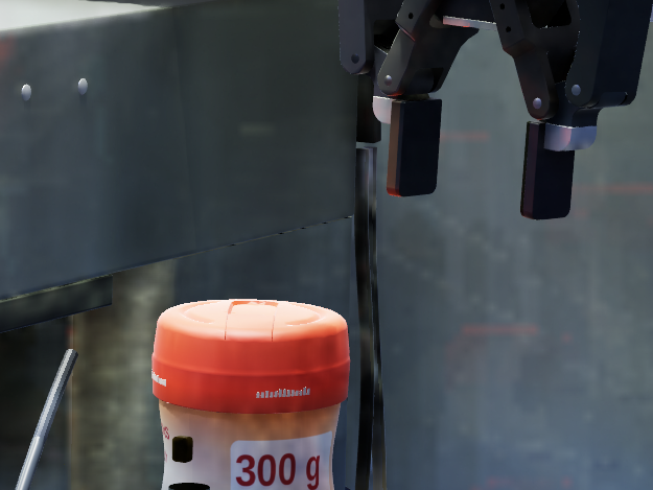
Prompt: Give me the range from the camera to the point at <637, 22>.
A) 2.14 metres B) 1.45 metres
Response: B) 1.45 metres

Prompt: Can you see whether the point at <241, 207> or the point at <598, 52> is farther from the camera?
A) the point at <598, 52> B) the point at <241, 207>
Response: B) the point at <241, 207>

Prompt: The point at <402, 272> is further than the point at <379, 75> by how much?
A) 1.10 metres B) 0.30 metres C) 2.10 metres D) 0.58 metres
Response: D) 0.58 metres

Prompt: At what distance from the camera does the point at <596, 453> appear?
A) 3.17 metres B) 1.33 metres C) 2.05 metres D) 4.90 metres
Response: C) 2.05 metres

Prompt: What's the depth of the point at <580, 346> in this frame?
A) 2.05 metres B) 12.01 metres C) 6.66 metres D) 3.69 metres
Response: A) 2.05 metres

